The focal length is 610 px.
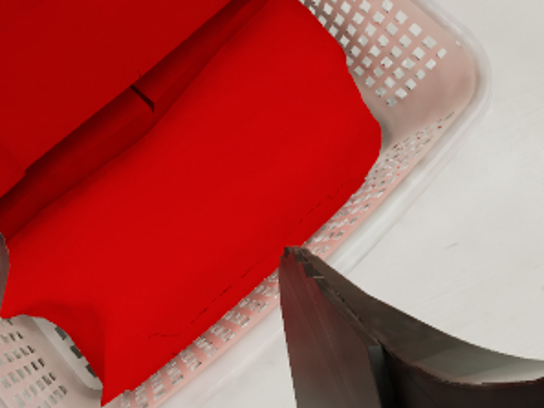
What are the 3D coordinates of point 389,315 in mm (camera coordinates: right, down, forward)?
(20, 19, 101)

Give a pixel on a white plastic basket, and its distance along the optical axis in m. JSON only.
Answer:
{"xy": [464, 75], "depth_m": 0.351}

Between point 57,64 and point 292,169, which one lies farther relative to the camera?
point 292,169

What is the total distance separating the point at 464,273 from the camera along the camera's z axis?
420mm

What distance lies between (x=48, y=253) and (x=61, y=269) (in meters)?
0.013

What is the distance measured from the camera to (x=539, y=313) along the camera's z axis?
41.8cm

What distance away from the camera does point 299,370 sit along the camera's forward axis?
13.1 cm

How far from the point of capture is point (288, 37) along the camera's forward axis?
399 mm

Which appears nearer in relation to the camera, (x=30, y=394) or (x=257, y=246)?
(x=30, y=394)

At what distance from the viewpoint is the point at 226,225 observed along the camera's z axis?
0.357 metres

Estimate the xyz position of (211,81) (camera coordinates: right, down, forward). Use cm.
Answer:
(-3.8, -7.8, 38.2)

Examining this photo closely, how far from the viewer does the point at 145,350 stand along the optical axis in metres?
0.330

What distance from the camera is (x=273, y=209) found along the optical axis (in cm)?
36.4

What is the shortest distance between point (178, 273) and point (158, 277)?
1.2cm

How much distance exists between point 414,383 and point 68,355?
0.331m

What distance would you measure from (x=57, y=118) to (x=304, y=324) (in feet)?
0.648

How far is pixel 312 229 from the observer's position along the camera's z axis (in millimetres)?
363
